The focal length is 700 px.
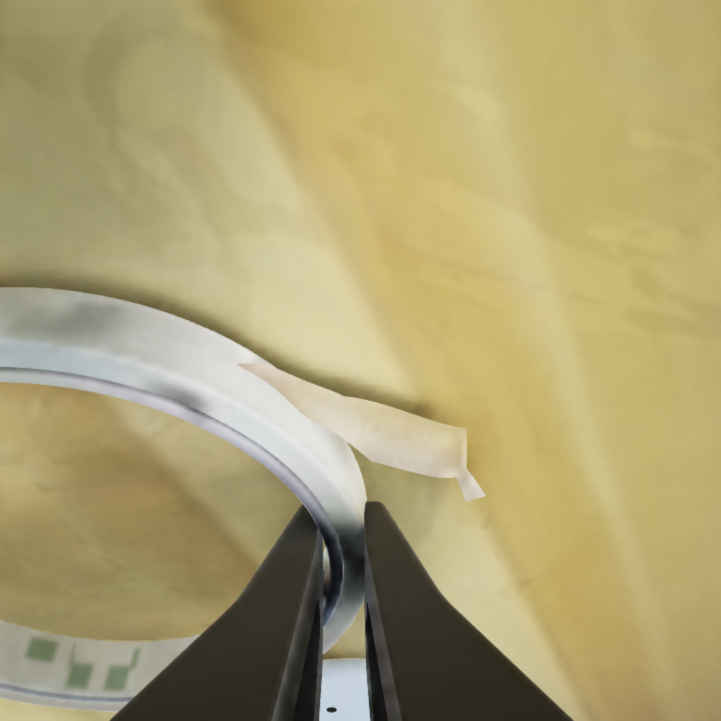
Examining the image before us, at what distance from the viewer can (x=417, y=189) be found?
0.09 m

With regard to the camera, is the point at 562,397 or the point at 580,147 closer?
the point at 580,147

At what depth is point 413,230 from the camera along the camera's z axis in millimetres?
95

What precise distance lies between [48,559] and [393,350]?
86 mm

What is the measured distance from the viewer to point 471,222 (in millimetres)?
95

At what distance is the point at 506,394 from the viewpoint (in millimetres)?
114

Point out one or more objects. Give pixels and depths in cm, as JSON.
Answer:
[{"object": "white tape roll", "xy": [48, 353], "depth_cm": 8.0}]

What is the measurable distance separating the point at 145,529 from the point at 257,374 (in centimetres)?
6.0

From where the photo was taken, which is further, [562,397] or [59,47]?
[562,397]

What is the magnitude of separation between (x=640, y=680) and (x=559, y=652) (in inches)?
1.08

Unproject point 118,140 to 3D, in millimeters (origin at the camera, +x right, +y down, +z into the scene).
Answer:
(-30, -27, 87)

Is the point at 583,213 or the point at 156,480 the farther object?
the point at 156,480

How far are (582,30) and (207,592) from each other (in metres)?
0.13

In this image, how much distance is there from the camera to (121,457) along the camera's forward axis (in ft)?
0.40

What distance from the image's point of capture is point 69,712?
0.594 feet

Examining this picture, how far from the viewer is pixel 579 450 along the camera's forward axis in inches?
4.85

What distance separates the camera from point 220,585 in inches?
5.78

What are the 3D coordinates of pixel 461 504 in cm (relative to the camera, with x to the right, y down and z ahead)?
(1.9, 2.7, 13.2)
